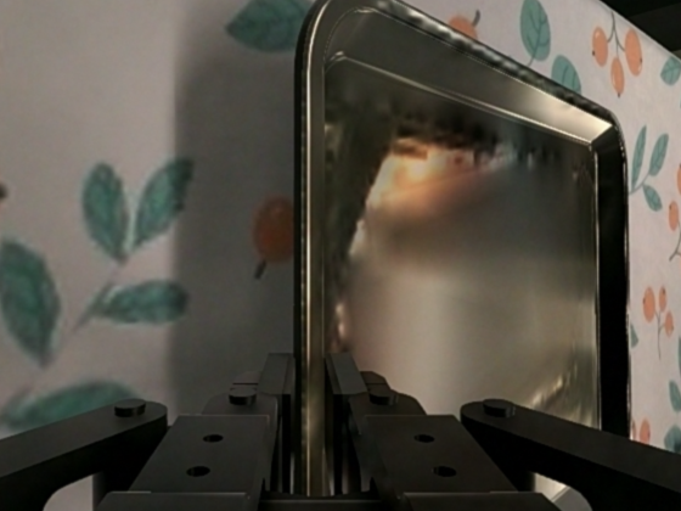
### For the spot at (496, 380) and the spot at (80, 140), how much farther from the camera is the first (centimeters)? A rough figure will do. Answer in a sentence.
The additional distance from the camera to the spot at (496, 380), beyond the spot at (80, 140), is 10 cm.

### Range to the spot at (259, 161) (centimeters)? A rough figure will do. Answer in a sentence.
From the lens, the spot at (259, 161) is about 17 cm away.

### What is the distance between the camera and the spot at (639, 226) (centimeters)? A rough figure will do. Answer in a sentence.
The spot at (639, 226) appears at a camera distance of 38 cm.

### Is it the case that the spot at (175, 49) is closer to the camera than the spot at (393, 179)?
Yep.

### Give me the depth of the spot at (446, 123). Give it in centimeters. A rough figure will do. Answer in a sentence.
In camera coordinates, the spot at (446, 123) has a depth of 20 cm.

